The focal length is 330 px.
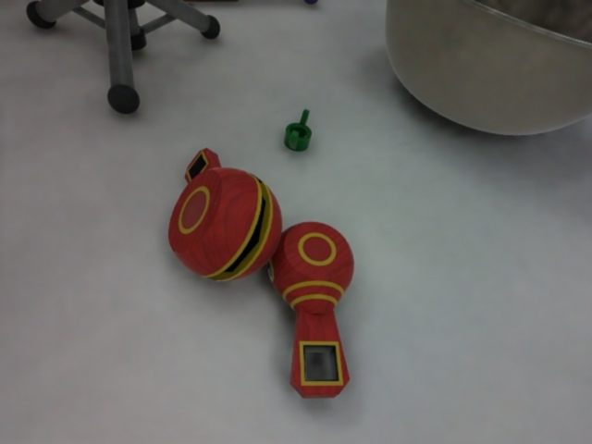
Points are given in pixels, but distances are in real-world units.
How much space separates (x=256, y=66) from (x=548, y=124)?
233 mm

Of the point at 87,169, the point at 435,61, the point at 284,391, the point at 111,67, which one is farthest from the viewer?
the point at 435,61

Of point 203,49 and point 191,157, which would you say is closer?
point 191,157

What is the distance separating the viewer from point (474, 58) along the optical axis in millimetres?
209

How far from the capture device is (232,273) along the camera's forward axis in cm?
13.7

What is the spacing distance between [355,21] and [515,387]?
0.391 metres

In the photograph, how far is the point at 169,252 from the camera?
163mm

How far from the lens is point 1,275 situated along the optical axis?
14.3cm

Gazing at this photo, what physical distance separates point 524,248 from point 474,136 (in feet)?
0.373

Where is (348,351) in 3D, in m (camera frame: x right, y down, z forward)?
(0.024, 0.059, 0.149)

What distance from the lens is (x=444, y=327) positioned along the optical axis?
164mm

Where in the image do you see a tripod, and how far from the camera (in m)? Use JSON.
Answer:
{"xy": [118, 19], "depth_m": 0.209}

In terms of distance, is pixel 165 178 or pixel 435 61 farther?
pixel 435 61

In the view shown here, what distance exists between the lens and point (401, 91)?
30.3 centimetres

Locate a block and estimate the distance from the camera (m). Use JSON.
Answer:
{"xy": [242, 214], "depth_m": 0.125}

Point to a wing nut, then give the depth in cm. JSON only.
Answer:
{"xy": [294, 137], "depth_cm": 20.7}

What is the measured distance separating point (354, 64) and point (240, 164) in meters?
0.185

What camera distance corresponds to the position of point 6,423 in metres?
0.113

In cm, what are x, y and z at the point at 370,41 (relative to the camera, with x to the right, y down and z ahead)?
(8.2, -19.8, 35.8)

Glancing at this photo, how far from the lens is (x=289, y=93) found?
0.878 ft
